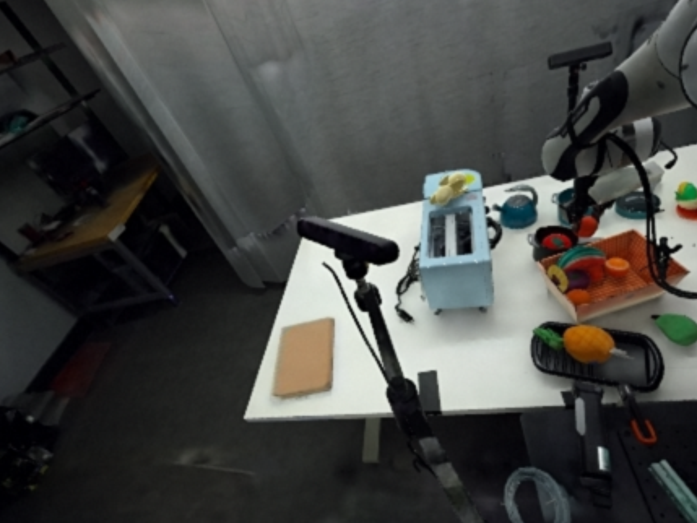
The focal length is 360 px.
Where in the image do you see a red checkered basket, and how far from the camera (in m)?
(644, 289), 0.815 m

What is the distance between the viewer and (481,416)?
5.027 feet

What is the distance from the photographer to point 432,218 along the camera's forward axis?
113.9 centimetres

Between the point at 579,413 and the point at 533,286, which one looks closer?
the point at 579,413

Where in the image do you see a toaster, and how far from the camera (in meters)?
(458, 273), 0.930 meters

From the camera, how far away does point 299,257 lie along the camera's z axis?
1.52 meters

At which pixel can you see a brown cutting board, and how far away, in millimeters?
(307, 366), 1073 millimeters

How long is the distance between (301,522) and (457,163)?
179.8cm

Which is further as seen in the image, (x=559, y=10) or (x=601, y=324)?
(x=559, y=10)

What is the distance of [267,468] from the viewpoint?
66.41 inches

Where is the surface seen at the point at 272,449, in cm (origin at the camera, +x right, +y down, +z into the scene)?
(-37.4, 93.2, 175.2)

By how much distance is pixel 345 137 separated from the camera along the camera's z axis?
71.32 inches

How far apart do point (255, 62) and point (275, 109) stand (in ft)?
0.65

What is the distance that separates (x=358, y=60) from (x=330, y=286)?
3.216ft

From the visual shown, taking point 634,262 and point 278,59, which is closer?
point 634,262

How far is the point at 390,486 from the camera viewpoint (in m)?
1.45

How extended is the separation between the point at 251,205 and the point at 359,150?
2.420 feet

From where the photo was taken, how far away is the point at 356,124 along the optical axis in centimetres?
175.7

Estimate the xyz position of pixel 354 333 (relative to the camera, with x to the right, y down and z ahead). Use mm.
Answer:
(23, 230, 1120)

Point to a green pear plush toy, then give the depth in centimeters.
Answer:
(668, 322), 78.2 centimeters

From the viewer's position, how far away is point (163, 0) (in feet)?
4.98

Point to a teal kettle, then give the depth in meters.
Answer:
(507, 213), 1.211 meters

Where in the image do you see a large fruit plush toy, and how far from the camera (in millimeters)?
[584,340], 770 millimeters
